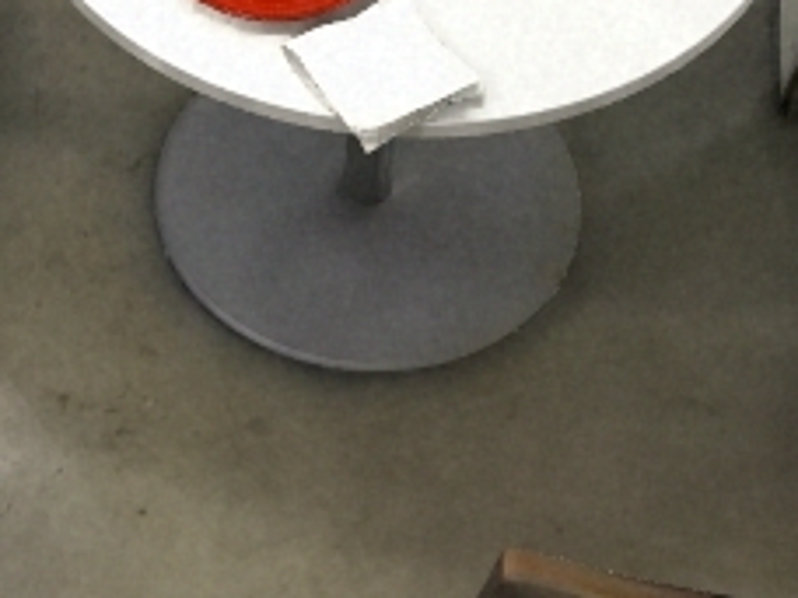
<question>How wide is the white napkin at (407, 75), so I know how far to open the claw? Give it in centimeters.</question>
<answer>Something like 14 cm.</answer>
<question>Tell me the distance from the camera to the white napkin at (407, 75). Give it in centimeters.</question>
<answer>Close to 229 cm.</answer>
